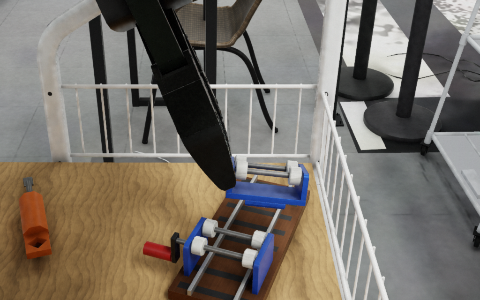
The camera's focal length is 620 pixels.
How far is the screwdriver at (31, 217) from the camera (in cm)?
49.1
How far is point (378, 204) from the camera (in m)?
2.095
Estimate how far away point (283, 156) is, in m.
0.610
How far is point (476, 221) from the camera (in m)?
2.029
